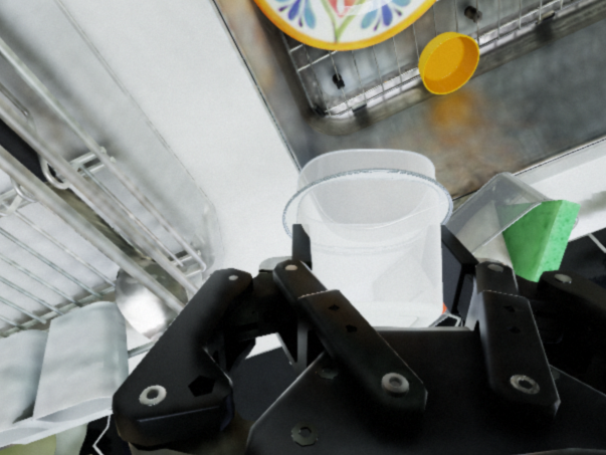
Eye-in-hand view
From this vantage point, how far off is the grey utensil holder at (x=22, y=397)? A rough figure will do.
Answer:
Approx. 0.32 m.
Quick one: depth of the sink grid at (x=476, y=17)? A rough figure will do.
Answer:
Approx. 0.51 m.
Which has the larger distance to the camera, pixel (x=116, y=145) or pixel (x=574, y=454)?
Answer:
Pixel (x=116, y=145).
